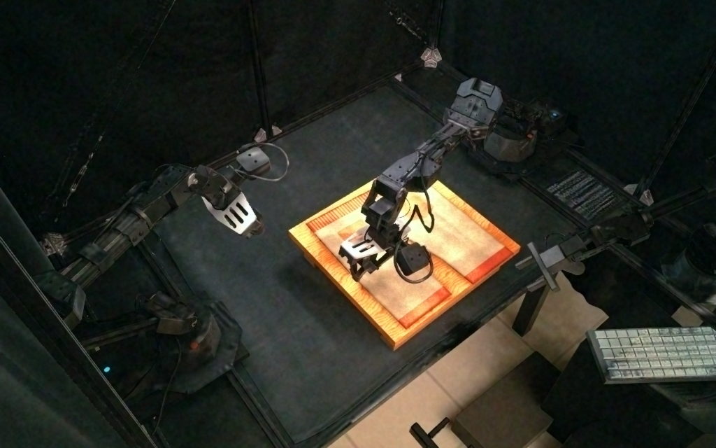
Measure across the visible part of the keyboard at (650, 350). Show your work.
True span ~ 14.5 cm
Endpoints: (650, 327), (652, 382)
Span in the image = sqrt((652 - 650)**2 + (382 - 327)**2) = 55 px
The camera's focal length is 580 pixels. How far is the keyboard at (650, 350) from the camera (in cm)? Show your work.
Distance = focal length * true span / span in the image = 580 * 14.5 / 55 = 152.9 cm
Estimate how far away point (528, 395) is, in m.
1.82
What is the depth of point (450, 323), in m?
1.23
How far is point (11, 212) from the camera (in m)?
1.00
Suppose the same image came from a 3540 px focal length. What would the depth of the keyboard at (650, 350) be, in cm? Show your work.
Distance = focal length * true span / span in the image = 3540 * 14.5 / 55 = 933.3 cm
